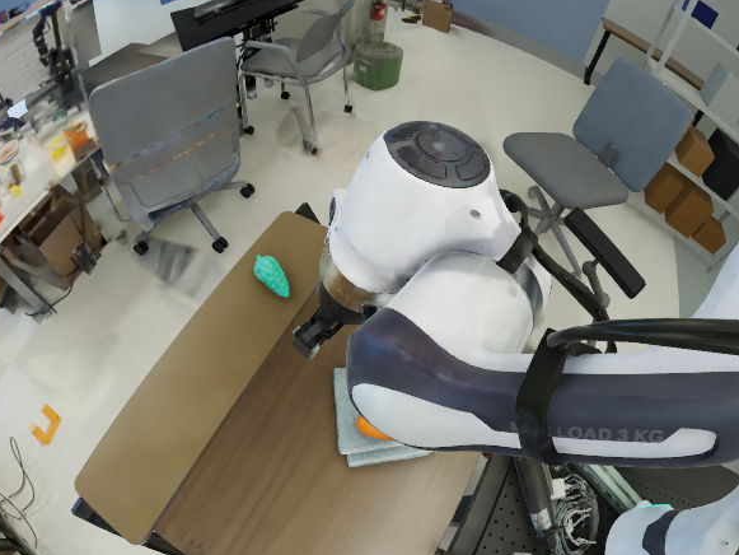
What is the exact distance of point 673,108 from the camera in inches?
48.12

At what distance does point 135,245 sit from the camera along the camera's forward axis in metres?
1.535

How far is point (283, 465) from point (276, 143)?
74.92 inches

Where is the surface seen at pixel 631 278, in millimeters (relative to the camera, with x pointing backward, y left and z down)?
(-508, -413, -3)

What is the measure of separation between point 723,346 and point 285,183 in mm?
1980

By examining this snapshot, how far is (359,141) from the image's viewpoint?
7.133ft

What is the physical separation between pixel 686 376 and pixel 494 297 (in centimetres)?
12.6

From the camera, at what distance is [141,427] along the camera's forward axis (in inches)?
18.45

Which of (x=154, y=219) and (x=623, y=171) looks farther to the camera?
(x=623, y=171)

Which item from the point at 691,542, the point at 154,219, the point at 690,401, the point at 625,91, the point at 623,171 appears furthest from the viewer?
the point at 623,171

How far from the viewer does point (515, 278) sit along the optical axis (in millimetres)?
238

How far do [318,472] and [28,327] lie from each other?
166.2 centimetres

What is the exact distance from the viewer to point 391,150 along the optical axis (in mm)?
223

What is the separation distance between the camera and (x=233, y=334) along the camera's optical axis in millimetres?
573

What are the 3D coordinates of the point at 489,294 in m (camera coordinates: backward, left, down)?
(-0.225, -0.073, 0.010)

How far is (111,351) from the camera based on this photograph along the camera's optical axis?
4.292 feet

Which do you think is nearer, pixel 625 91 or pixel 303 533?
pixel 303 533

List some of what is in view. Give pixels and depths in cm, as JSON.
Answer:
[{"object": "office chair", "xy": [146, 115], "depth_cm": 89.5}, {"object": "teal toy grapes", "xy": [267, 271], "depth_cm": 60.2}]
